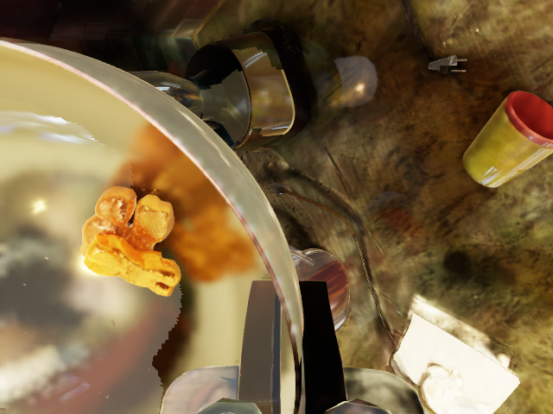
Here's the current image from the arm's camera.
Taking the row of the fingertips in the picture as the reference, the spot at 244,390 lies below it.
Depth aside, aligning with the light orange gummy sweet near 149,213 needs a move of 4 cm to the left and 1 cm up.
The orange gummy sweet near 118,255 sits 6 cm from the gripper's fingertips.
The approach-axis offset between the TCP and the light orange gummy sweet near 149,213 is 3 cm.
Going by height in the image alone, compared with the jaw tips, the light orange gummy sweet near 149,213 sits higher.
